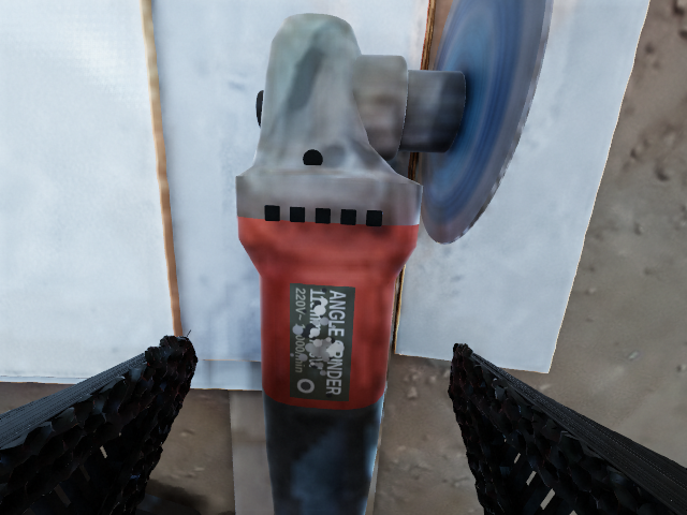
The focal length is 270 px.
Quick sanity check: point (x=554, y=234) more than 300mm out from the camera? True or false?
false
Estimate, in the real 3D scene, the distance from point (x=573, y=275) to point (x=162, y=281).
roughly 245mm
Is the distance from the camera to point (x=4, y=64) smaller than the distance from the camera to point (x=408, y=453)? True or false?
true
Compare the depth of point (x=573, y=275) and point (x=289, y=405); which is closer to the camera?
That's point (x=289, y=405).
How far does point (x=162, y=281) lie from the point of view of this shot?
I'd estimate 150mm.
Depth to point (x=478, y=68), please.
Around 84mm.
